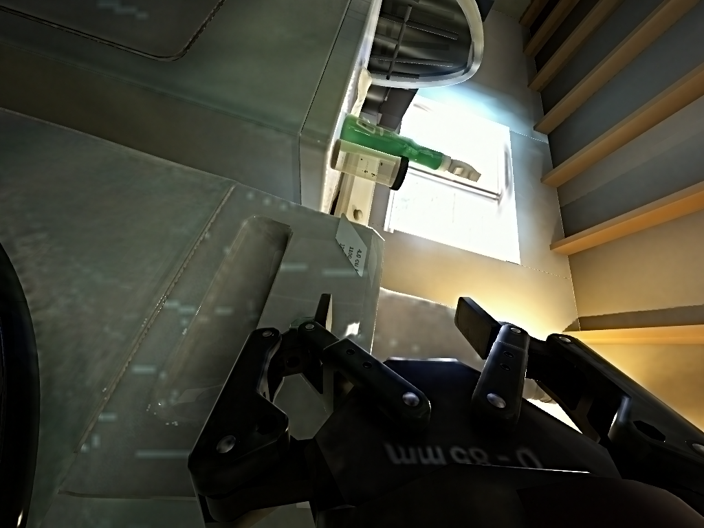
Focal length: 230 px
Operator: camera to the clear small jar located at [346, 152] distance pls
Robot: 31.2 cm
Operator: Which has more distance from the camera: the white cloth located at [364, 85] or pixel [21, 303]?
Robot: the white cloth located at [364, 85]
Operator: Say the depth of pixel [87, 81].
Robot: 25.6 cm
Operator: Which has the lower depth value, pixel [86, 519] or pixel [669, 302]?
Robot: pixel [86, 519]
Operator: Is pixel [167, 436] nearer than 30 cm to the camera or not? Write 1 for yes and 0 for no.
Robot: 1
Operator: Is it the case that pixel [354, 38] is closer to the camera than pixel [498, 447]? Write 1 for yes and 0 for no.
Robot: 0
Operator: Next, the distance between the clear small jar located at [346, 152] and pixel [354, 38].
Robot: 19.7 cm
